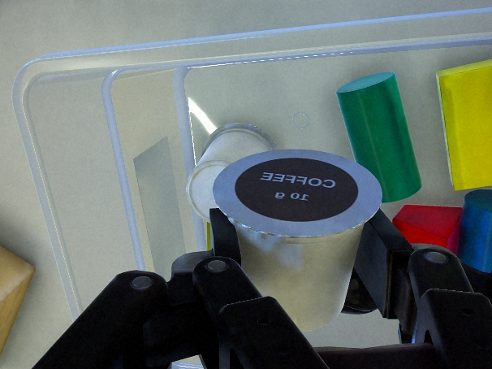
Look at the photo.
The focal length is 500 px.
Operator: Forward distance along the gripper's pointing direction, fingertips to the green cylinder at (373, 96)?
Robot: Something like 0.075 metres.
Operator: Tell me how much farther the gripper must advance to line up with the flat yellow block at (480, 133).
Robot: About 0.073 metres, forward only.
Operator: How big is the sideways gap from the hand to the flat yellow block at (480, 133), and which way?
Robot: Should be 0.104 metres right.
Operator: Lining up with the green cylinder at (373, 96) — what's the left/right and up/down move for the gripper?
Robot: Approximately 0.051 metres right and 0.030 metres up.
